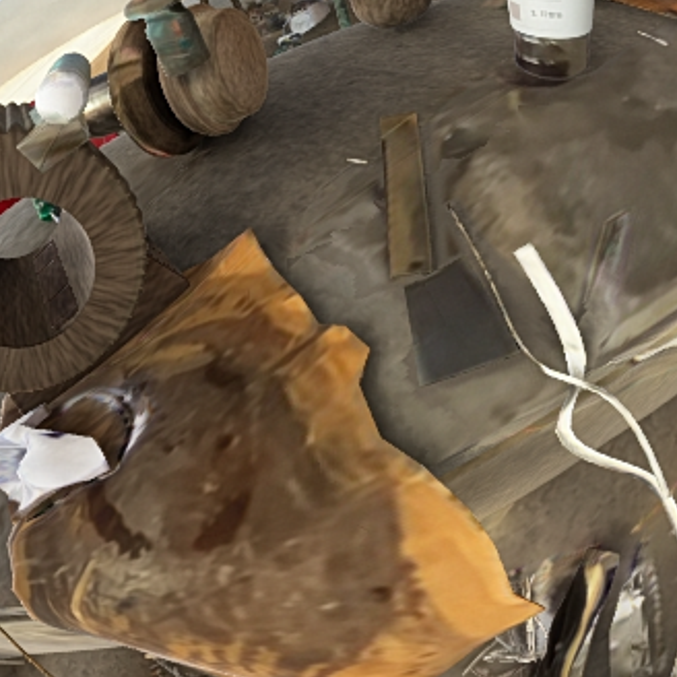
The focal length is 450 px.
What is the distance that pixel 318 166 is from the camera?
0.381m

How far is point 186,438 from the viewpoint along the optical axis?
262 millimetres

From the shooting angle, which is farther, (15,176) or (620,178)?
(620,178)

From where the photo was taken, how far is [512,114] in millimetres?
352

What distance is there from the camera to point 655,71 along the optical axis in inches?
13.56

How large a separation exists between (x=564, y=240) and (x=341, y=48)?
17.64 inches

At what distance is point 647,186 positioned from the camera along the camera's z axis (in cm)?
26.9

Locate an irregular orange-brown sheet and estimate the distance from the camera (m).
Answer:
[211,465], 0.248 m

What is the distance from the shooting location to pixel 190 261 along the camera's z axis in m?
0.360

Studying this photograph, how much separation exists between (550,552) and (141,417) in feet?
1.313

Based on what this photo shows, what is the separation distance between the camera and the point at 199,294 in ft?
1.072

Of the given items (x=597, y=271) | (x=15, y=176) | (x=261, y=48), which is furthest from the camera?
(x=261, y=48)

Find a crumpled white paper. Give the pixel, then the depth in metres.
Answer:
(46, 463), 0.250 metres

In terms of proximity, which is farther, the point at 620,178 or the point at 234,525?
the point at 620,178

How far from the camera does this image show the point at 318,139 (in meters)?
0.406

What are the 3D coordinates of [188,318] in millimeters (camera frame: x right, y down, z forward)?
(-109, -13, 317)

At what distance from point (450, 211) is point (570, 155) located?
117 millimetres

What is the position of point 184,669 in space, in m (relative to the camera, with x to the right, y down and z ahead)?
(-0.182, 0.390, 0.413)

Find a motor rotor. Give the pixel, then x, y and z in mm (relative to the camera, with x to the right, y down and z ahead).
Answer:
[186, 69], at (-132, -221, 318)

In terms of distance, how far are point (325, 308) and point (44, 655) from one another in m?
0.643
